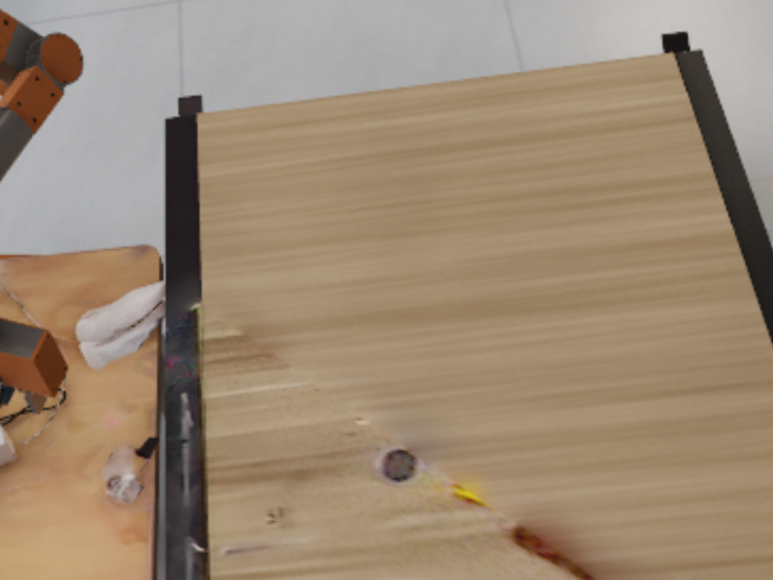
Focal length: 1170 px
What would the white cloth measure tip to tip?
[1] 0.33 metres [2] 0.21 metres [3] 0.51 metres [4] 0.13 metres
4
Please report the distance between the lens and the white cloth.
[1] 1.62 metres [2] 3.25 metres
1
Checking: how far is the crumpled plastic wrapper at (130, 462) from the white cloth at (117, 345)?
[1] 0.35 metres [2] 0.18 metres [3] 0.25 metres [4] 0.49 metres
2
